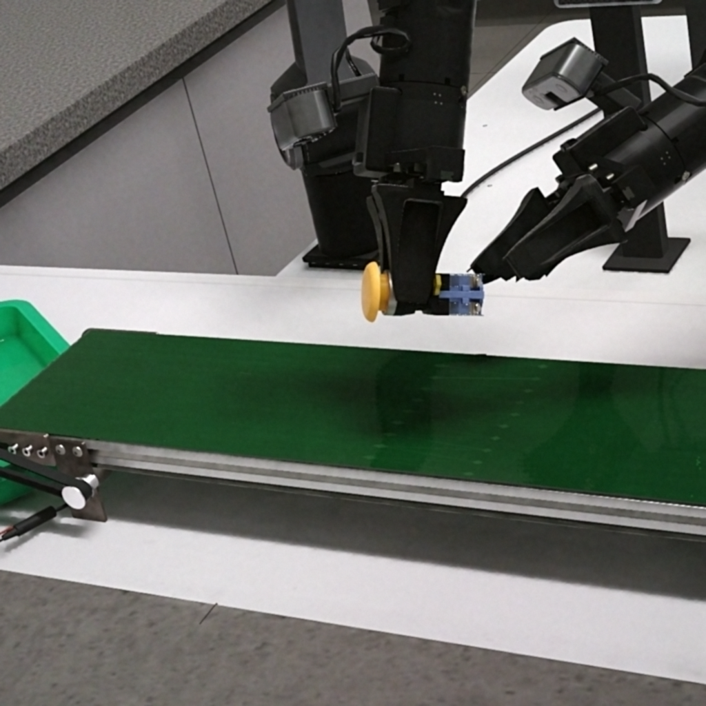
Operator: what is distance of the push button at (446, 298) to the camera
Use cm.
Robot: 95.2
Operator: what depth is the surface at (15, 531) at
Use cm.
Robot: 110.2
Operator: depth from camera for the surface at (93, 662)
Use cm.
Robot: 81.6
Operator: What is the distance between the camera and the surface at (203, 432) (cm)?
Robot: 105.8
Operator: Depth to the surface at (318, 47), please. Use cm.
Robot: 130.4
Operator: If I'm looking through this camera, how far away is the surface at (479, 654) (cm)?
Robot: 75.5
